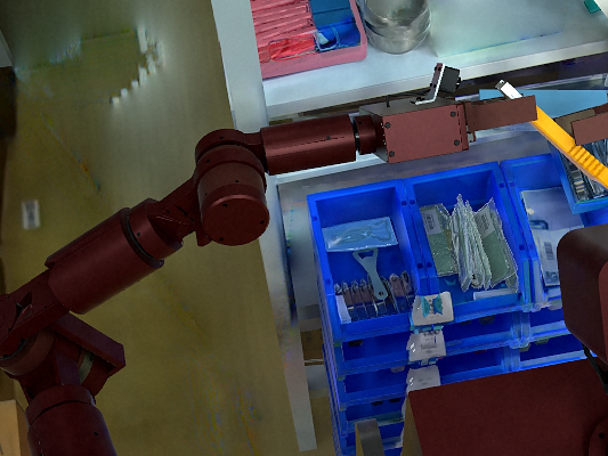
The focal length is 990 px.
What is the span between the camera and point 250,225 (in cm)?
86.7

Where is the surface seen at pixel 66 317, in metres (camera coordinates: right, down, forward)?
(-0.239, 0.090, 0.995)

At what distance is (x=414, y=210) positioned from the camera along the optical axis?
1.210 meters

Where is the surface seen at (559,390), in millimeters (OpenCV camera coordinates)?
(182, 116, 705)

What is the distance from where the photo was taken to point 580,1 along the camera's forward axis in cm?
121.0

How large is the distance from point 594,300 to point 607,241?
0.038m

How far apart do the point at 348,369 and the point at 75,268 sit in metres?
0.474

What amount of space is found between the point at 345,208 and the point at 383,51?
0.202 metres

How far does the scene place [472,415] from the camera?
69.9 centimetres

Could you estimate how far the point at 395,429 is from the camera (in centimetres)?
160.3

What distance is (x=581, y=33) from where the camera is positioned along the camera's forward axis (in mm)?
1183

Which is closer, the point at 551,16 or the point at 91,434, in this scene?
the point at 91,434

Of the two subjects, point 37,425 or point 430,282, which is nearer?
point 37,425

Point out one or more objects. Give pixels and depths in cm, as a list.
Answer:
- blue bin (470, 188): 126.1 cm
- orange utility knife (582, 160): 94.1 cm
- green packet (460, 242): 123.4 cm

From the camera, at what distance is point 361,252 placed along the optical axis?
126.4 cm

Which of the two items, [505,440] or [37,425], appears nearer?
[505,440]

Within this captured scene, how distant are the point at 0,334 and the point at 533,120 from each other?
55.0cm

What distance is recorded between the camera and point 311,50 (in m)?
1.170
